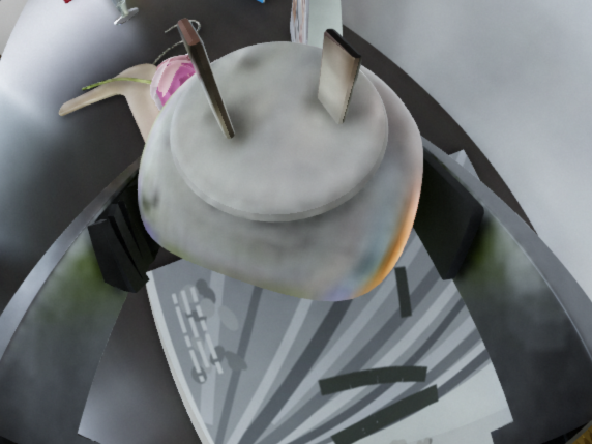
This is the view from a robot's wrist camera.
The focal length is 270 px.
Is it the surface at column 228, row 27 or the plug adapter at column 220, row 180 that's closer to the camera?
plug adapter at column 220, row 180

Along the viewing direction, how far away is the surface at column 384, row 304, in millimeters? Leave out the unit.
170

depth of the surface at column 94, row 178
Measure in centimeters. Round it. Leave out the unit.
20

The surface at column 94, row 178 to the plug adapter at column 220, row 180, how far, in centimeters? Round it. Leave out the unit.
25

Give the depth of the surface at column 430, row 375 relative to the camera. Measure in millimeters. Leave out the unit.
156

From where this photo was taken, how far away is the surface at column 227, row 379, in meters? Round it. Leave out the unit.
0.16

